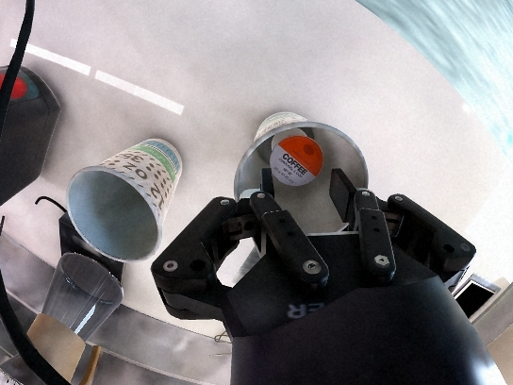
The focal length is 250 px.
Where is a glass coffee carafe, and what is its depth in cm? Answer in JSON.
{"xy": [79, 304], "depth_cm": 24.7}
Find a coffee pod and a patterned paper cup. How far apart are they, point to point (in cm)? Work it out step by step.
Coffee pod: pixel (291, 157), depth ≈ 19.9 cm
Patterned paper cup: pixel (107, 201), depth ≈ 21.1 cm
Difference in the image plane ≈ 17.9 cm
Depth difference = 21.1 − 19.9 = 1.2 cm
Straight-line distance = √(difference in the image plane² + depth difference²) = √(17.9² + 1.2²) = 17.9 cm
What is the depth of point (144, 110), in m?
0.237
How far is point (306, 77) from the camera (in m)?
0.224
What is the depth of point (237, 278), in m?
0.345
